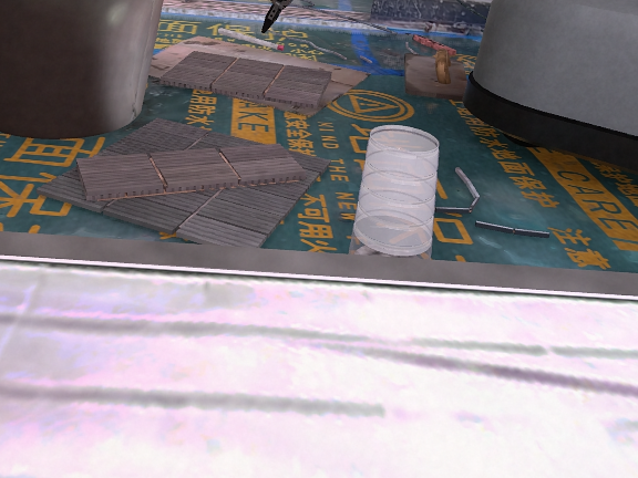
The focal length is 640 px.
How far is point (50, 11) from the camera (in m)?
0.825
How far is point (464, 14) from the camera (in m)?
1.728
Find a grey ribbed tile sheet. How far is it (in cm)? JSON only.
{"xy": [185, 216], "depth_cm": 76.7}
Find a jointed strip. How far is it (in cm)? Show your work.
Position in the image: (532, 232)
Endpoints: (475, 224), (549, 236)
Size in the image = √((549 − 475)² + (236 − 224)²) = 75 px
Actual size ≈ 9.2 cm
Distance = focal length × actual size / size in the image = 640 × 9.2 / 75 = 78.5 cm
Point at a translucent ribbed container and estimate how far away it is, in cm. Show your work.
Position in the image: (381, 232)
Endpoints: (360, 188), (435, 194)
Size in the image = √((435 − 360)² + (194 − 188)²) = 75 px
Actual size ≈ 7.6 cm
Distance = focal length × actual size / size in the image = 640 × 7.6 / 75 = 64.9 cm
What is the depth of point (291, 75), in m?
1.247
